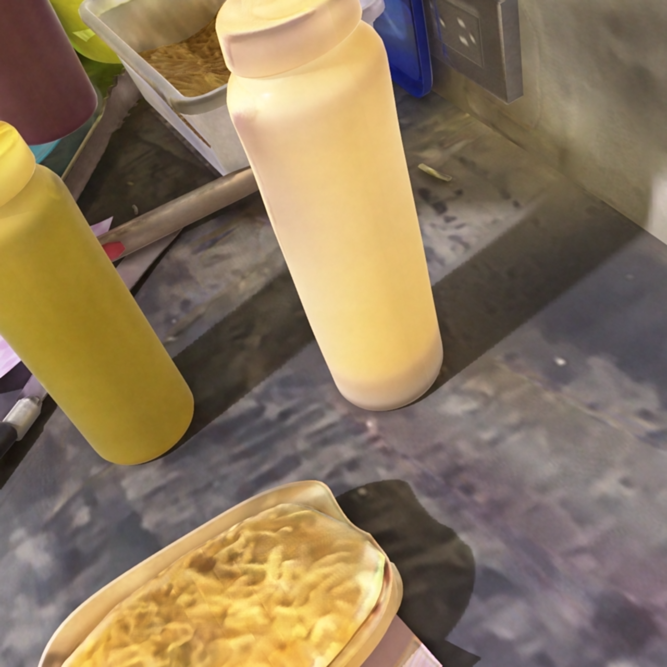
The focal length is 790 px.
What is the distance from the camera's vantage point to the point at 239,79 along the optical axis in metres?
0.306

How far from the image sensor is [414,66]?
2.085 feet

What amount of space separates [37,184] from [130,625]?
0.197m

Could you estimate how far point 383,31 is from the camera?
660mm

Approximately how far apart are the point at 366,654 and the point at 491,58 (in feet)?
1.283

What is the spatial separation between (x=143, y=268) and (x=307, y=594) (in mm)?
323

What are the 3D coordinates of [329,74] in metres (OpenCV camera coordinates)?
(-0.001, -0.097, 0.298)

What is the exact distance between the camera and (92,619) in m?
0.354

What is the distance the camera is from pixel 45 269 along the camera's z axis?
0.358m

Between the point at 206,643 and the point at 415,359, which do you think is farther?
the point at 415,359

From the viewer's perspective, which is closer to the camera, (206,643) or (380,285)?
(206,643)

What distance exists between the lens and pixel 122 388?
42.0 cm

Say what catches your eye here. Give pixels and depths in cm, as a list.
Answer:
- orange sauce bottle [305,130]: 30.3 cm
- yellow mustard bottle [55,279]: 36.4 cm

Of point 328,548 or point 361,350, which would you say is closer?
point 328,548

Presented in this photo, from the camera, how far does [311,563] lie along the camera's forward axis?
33.9 centimetres

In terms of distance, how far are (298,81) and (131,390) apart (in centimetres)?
20.2

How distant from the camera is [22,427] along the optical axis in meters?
0.496

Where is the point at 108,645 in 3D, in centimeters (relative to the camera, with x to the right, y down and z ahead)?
(-9.5, 13.2, 33.6)
